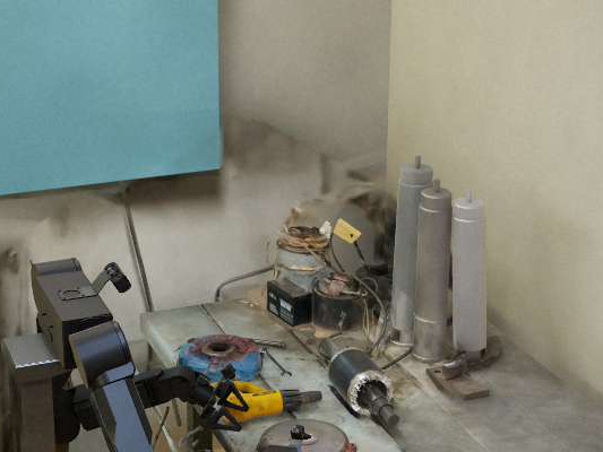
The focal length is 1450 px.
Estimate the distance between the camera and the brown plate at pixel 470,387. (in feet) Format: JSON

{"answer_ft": 12.6}

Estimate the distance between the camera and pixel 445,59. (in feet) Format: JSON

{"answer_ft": 15.1}

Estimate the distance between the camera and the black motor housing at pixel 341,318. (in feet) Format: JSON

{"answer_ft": 13.7}

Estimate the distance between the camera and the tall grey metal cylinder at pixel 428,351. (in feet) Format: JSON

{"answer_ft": 13.2}

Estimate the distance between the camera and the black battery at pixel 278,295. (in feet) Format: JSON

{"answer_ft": 14.0}

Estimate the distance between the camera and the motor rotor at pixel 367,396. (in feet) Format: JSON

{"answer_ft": 12.1}

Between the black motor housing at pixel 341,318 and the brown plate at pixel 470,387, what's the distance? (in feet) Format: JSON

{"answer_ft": 1.6}

